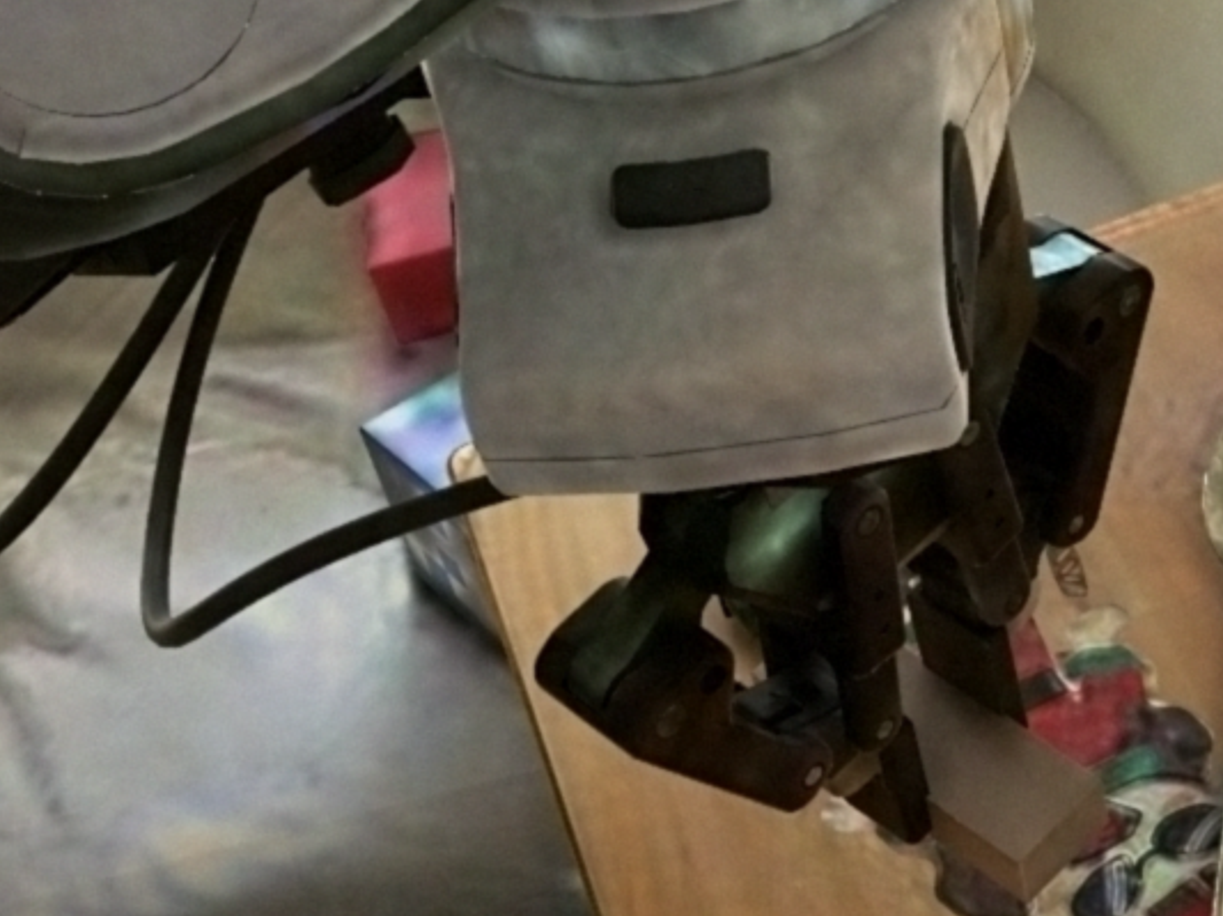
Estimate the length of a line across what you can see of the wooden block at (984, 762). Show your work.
Physical size ≈ 2.8 cm
Opposite edges: (934, 837), (1012, 721)
Size in pixels = √((1012 - 934)² + (837 - 721)²) = 140 px
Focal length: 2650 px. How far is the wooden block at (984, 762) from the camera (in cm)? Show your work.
Distance from the camera = focal length × physical size / size in pixels = 2650 × 2.8 / 140 = 53.0 cm
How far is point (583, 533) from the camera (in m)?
0.673
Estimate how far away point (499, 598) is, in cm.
66.1
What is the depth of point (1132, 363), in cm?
49.7
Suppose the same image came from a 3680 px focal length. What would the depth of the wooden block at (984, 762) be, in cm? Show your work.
Distance from the camera = focal length × physical size / size in pixels = 3680 × 2.8 / 140 = 73.6 cm
